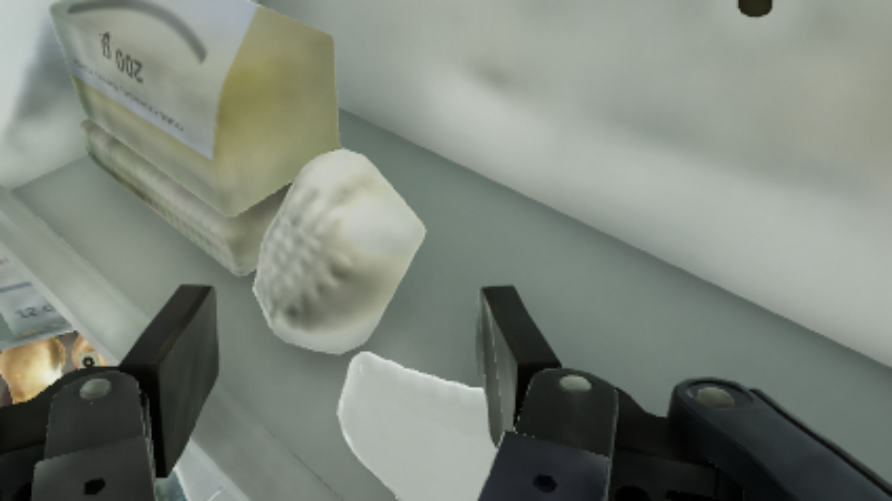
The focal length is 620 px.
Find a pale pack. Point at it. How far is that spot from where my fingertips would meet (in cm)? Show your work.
Where the fingertips would meet: pixel (350, 314), depth ≈ 14.3 cm
Pale pack: pixel (211, 114), depth ≈ 14.7 cm
Forward = object depth − fingertip depth = 14.7 − 14.3 = 0.4 cm
Right of the fingertips ≈ -3.3 cm
Down from the fingertips ≈ -4.6 cm
Total distance = √(forward² + right² + down²) = √(0.4² + (-3.3)² + (-4.6)²) = 5.7 cm
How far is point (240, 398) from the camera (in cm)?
14.6
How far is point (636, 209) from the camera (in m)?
0.179
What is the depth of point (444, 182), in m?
0.211
